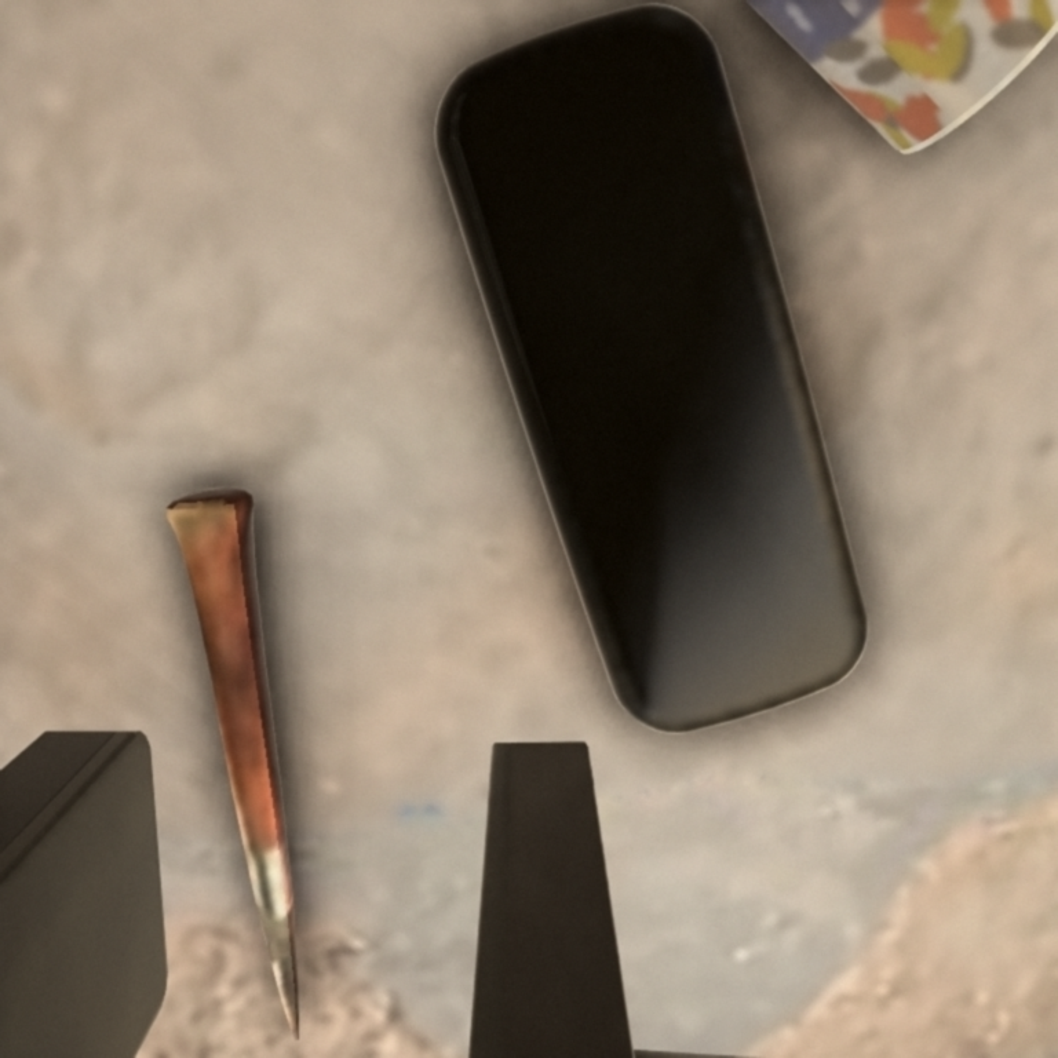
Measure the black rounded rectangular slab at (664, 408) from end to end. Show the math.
Actual span ≈ 11.2 cm
Edge pixels: (556, 27), (753, 716)
Apparent span = √((753 - 556)² + (716 - 27)²) = 717 px
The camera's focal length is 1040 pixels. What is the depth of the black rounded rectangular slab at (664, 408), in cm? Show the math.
Depth = focal length · actual span / apparent span = 1040 · 11.2 / 717 = 16.2 cm
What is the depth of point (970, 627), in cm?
18.8
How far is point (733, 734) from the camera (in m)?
0.191
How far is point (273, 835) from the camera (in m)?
0.184
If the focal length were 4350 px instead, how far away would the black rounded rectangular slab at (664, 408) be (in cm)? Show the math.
Depth = focal length · actual span / apparent span = 4350 · 11.2 / 717 = 67.9 cm
